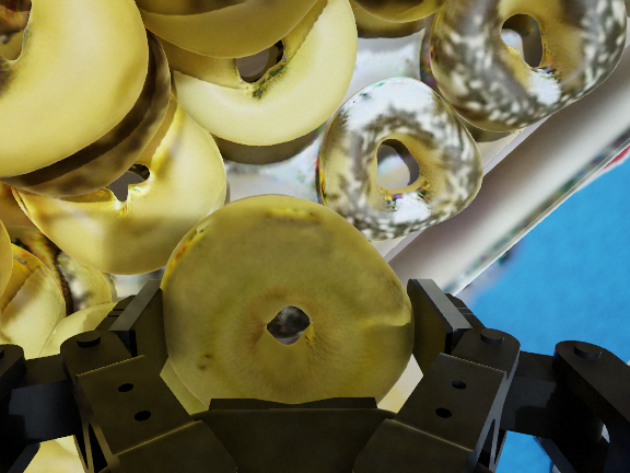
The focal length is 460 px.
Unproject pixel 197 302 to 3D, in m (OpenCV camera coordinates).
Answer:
(-0.033, 0.019, 0.129)

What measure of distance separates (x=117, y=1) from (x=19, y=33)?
0.04 m

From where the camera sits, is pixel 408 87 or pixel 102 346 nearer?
pixel 102 346

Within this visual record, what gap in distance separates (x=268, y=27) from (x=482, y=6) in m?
0.10

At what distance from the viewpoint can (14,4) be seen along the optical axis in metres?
0.12

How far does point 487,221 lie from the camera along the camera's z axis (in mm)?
195

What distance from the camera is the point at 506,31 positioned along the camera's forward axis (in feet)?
0.67

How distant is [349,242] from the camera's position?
5.09 inches

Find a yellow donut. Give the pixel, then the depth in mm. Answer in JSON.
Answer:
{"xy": [223, 329], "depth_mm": 132}

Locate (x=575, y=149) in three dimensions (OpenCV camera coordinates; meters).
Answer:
(0.103, -0.034, 0.185)

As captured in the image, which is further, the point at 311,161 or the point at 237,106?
the point at 311,161

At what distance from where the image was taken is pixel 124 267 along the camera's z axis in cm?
16.9

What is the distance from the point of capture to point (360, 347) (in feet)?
0.45

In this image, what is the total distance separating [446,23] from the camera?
0.595ft

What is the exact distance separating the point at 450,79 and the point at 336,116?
0.157ft

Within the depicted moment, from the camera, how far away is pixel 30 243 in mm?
193

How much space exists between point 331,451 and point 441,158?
0.479 ft

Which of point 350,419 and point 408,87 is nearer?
point 350,419
